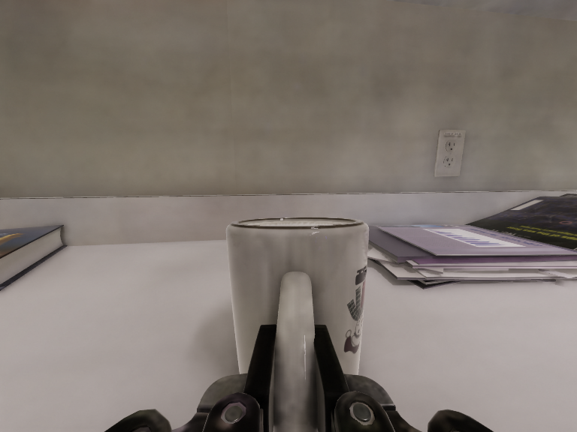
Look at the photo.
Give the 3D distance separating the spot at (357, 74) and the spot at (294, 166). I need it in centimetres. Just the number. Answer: 25.6
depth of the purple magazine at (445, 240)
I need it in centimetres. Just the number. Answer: 36.8
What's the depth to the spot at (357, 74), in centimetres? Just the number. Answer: 48.1
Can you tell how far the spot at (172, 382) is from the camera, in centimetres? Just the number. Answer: 14.7
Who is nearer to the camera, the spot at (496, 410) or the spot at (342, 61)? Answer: spot at (496, 410)
